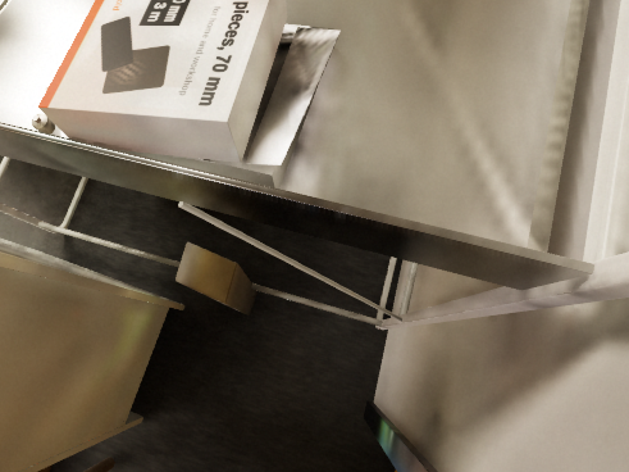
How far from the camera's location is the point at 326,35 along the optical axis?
0.357 metres

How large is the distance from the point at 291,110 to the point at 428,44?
173 mm

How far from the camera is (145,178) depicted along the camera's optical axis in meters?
0.346

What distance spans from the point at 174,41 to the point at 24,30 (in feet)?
0.896

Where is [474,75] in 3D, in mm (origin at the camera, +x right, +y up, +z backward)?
(145, 150, -403)

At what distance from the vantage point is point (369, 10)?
16.64 inches

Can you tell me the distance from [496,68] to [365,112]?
0.413 ft

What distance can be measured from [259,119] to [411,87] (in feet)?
0.507

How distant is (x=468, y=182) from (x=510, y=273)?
0.088m

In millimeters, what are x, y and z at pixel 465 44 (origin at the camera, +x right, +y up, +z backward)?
(140, 183, -412)

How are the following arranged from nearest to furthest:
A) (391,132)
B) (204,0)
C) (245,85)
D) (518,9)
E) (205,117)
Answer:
(205,117) → (245,85) → (204,0) → (391,132) → (518,9)

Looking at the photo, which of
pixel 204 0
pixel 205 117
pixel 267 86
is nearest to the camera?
pixel 205 117

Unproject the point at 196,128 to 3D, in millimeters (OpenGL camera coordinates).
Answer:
(-87, 78, -281)

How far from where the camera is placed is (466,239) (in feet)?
0.962

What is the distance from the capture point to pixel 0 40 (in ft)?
1.370

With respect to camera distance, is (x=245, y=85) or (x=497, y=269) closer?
(x=245, y=85)

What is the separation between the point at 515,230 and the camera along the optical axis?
0.366 m

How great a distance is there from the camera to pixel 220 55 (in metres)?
0.291

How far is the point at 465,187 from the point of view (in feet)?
1.230

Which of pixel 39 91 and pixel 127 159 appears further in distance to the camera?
pixel 39 91

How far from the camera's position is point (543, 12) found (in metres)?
0.420

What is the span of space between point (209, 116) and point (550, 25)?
345 millimetres

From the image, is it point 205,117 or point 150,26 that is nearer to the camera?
point 205,117
